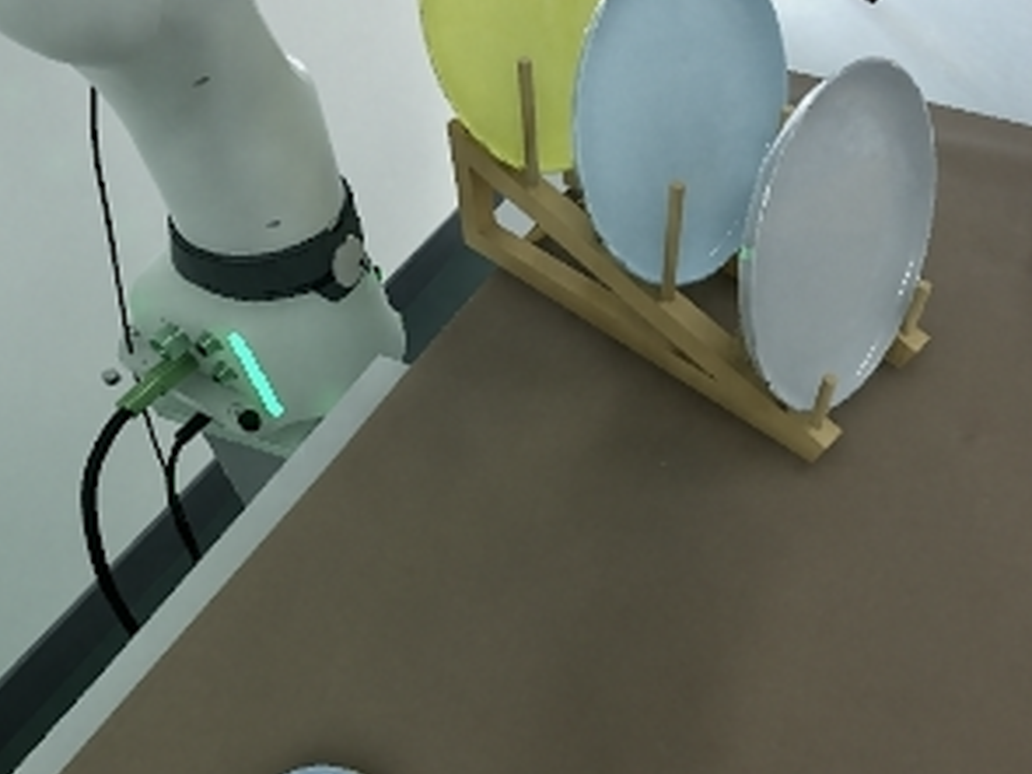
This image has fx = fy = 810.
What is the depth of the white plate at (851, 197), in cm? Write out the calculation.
True size: about 18.6 cm
Opposite edges: (792, 409), (881, 56)
Size in pixels = sqrt((881 - 792)^2 + (409 - 56)^2) = 364 px
Distance from the camera = focal length * true size / size in pixels = 810 * 18.6 / 364 = 41.4 cm
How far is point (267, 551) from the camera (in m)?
0.432
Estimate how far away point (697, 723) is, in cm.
37.7
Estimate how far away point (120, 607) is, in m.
0.615
